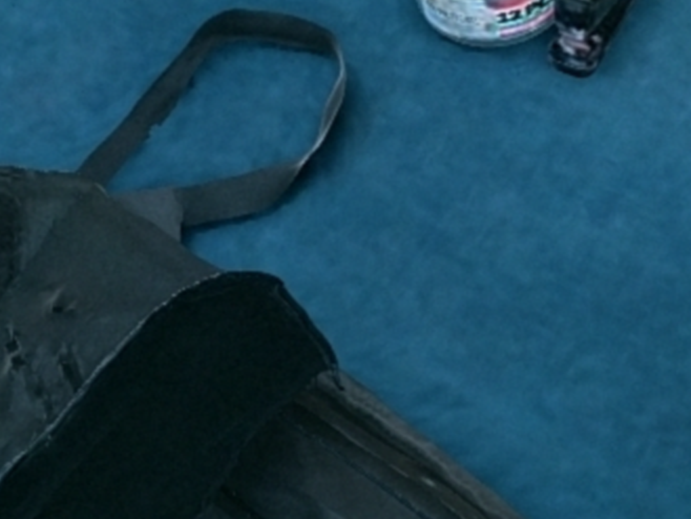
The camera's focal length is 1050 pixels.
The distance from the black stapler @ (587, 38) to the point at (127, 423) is 0.378 m.
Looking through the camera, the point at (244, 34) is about 0.677 m away.
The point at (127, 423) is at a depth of 0.367 m.
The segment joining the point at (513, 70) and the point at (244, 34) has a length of 0.176 m.
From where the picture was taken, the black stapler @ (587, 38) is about 0.613 m away.
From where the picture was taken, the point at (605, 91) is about 0.604 m away.
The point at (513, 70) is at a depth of 0.626 m.
